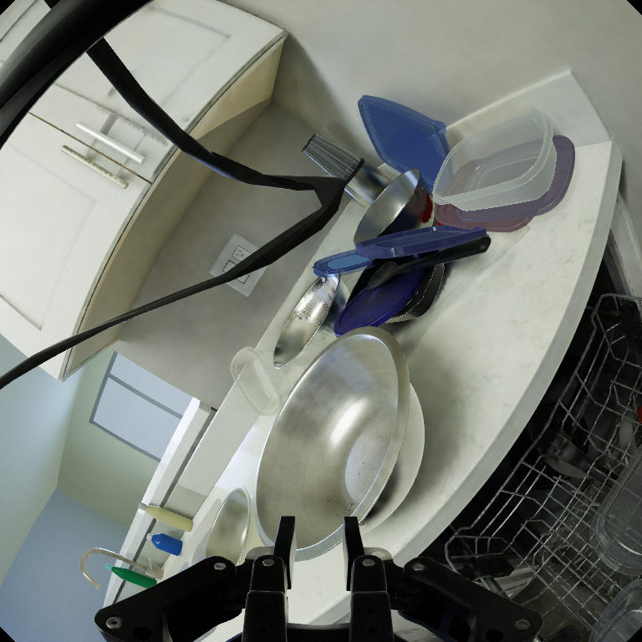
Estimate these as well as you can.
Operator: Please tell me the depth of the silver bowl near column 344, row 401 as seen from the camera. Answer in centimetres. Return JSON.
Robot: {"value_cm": 44.1}
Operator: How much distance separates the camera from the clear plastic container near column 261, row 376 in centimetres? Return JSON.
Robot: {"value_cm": 80.3}
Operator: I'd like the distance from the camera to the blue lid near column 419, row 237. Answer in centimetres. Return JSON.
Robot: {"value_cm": 43.4}
